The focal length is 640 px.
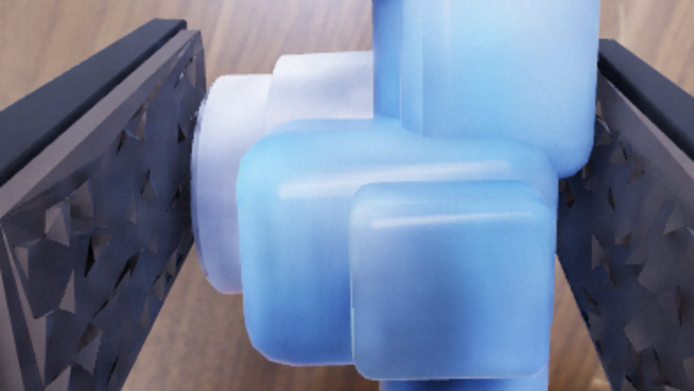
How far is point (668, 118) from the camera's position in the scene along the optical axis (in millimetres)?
54

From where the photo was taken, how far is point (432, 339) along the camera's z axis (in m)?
0.057

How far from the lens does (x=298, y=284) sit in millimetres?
64

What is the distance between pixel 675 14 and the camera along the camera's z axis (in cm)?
16.8

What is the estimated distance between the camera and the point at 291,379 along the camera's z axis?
207 mm

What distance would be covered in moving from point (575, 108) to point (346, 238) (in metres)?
0.026

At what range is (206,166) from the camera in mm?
74

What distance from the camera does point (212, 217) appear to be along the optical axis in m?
0.074

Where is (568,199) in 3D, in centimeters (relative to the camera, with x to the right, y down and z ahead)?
(2.6, 0.0, 7.3)

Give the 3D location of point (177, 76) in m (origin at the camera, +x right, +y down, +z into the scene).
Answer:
(-0.018, -0.013, 0.069)

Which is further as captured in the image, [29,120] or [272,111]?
[272,111]

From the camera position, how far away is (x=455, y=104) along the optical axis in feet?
0.200

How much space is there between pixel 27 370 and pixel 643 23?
0.172 metres

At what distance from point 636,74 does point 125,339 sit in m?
0.056

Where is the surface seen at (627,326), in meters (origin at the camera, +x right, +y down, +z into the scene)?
(0.024, 0.011, 0.055)

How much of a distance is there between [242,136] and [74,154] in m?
0.027

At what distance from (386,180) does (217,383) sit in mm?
164

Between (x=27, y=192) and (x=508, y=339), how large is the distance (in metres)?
0.039

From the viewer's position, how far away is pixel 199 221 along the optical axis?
7.4 cm

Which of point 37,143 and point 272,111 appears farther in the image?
point 272,111
